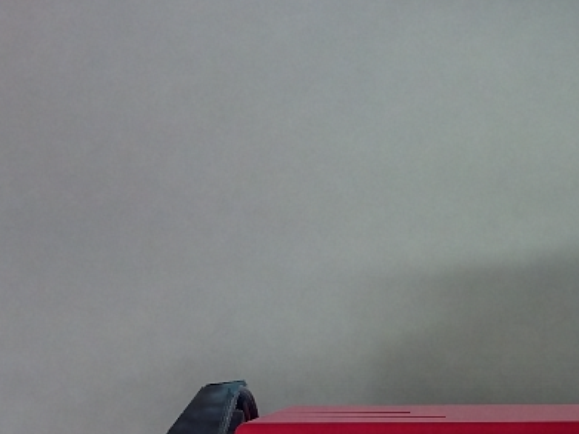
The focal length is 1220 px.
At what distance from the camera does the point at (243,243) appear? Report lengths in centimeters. 15.0
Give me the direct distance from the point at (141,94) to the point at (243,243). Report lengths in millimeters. 23
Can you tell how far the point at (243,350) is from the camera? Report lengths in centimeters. 14.8
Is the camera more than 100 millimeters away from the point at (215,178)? Yep.
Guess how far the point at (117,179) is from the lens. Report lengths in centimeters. 15.3
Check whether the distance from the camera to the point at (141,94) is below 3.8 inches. Nope.
